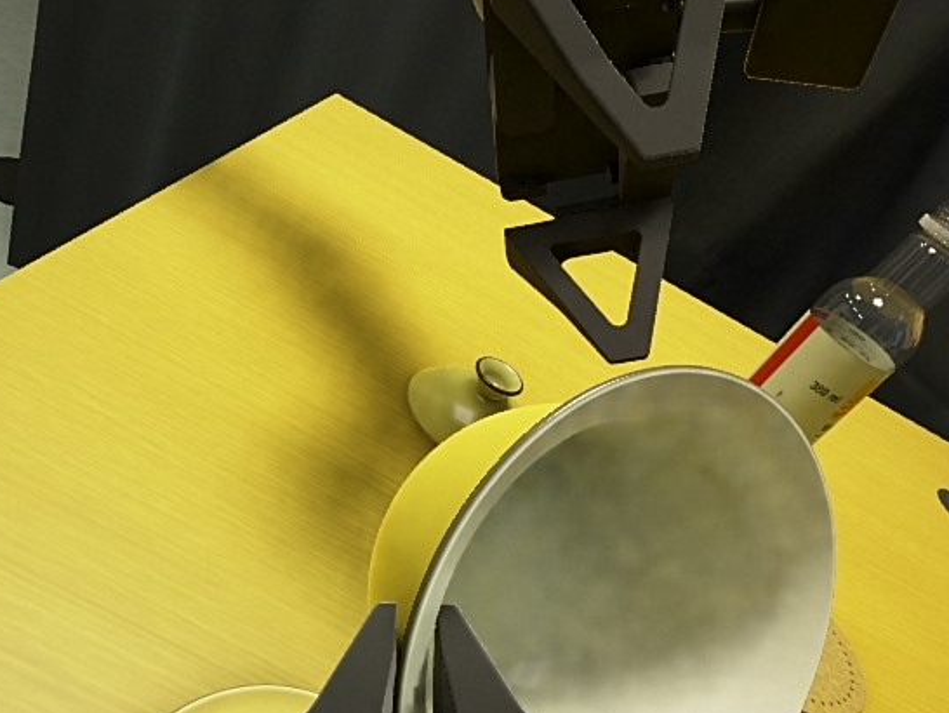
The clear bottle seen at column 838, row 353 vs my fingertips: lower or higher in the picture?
The clear bottle seen at column 838, row 353 is higher in the picture.

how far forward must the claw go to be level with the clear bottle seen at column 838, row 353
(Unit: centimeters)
Roughly 31.7 cm ahead of the tips.

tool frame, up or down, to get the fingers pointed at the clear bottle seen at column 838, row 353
Move the gripper down.

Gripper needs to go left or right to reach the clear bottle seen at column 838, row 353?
It's right for the clear bottle seen at column 838, row 353.

